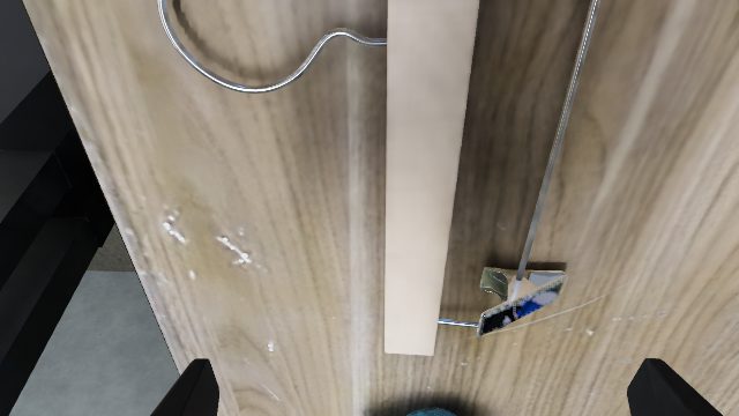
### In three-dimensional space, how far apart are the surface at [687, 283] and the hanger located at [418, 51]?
19.3 cm

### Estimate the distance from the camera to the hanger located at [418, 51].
17.4 cm

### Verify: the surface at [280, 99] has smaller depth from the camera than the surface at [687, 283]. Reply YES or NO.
YES

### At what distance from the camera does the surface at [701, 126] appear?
20.9 cm

